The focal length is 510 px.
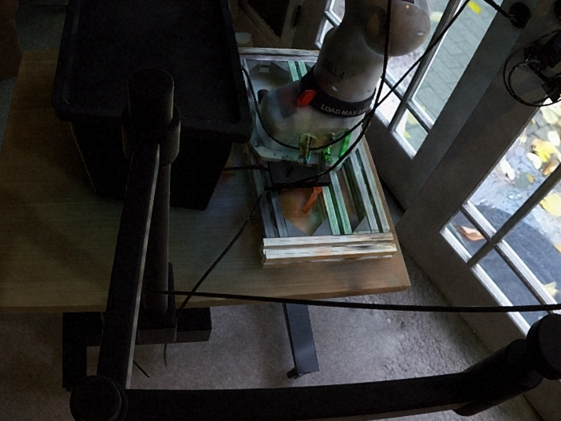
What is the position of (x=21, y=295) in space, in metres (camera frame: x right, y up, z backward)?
(-0.408, -0.137, -0.730)

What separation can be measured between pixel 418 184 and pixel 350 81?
102.5cm

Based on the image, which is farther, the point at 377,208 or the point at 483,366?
the point at 377,208

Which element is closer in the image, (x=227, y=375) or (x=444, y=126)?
(x=227, y=375)

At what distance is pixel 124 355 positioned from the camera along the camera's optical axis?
305 millimetres

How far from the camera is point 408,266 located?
1748 mm

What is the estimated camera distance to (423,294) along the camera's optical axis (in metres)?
1.698

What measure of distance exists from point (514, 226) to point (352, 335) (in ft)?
1.958

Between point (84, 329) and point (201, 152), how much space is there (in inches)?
25.17

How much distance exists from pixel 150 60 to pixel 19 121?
33.7 cm

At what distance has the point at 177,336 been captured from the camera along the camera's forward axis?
1232mm

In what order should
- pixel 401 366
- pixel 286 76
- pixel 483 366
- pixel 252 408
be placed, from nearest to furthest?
pixel 252 408 → pixel 483 366 → pixel 286 76 → pixel 401 366

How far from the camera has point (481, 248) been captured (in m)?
1.465

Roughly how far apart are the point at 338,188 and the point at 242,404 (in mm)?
686

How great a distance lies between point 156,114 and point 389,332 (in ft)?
4.503

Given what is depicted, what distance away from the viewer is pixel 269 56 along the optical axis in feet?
3.567

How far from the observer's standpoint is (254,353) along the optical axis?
58.00 inches

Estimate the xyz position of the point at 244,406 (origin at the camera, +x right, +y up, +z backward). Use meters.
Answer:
(-0.019, -0.107, -0.267)

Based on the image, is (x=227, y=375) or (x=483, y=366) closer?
(x=483, y=366)

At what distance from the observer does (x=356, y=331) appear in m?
1.575

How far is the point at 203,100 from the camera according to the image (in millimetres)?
754

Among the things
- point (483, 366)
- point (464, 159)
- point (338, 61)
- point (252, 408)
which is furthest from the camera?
point (464, 159)

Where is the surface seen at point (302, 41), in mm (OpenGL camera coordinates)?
(100, 702, -2054)
